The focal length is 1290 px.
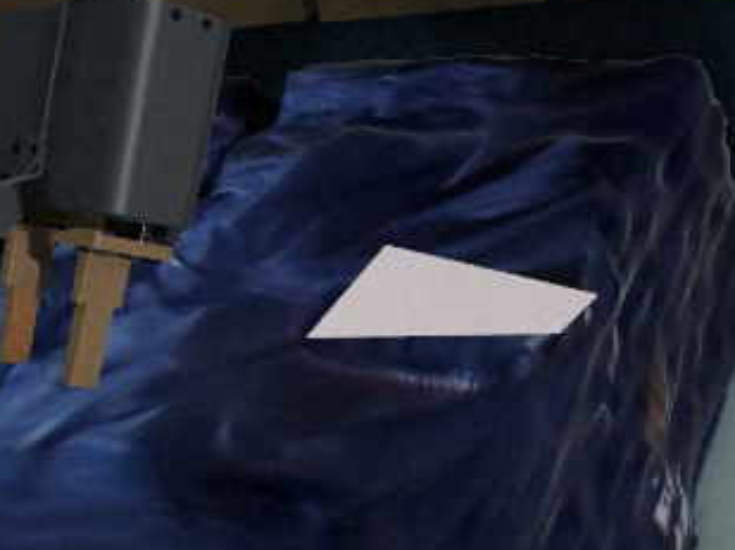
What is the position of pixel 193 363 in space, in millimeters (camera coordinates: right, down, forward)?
(-80, 41, 595)

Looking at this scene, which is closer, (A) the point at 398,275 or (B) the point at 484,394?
(B) the point at 484,394

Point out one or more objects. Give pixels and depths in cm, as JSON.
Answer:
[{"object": "folded jacket", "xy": [469, 265], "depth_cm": 64.8}]

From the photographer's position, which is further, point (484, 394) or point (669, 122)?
point (669, 122)

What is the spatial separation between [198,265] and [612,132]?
25.5cm

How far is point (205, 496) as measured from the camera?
50.3 cm

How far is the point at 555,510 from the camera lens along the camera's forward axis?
59.2 cm

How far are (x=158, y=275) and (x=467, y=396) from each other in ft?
0.62

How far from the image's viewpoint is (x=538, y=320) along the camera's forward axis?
0.60 meters

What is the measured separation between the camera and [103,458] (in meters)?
0.52

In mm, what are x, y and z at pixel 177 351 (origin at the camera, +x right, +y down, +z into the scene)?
(-90, 36, 605)

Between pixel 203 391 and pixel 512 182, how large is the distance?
241mm

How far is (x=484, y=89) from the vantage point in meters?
0.84

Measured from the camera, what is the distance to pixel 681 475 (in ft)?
2.46

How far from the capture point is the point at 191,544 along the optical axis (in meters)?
0.51

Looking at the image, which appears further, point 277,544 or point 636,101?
point 636,101

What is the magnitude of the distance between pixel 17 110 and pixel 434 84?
337 mm

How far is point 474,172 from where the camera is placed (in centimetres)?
74.2
